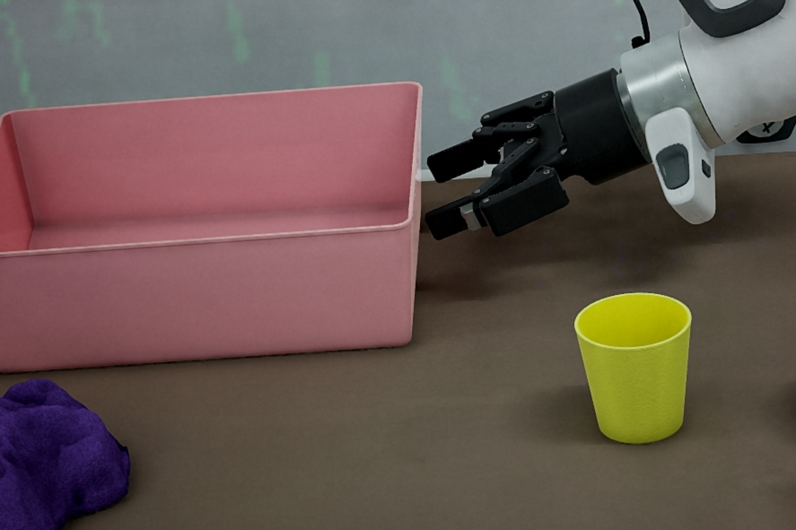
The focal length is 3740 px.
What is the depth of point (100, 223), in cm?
285.1
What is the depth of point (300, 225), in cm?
282.4
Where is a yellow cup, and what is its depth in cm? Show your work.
Location: (655, 355)
Endpoints: (633, 293), (633, 443)
Apparent span = 443 − 293 = 150 px
Physical span ≈ 10.3 cm
Distance = focal length × physical span / apparent span = 3740 × 10.3 / 150 = 256.8 cm
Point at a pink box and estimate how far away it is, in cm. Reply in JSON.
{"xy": [250, 173], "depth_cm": 283.3}
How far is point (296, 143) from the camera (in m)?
2.822
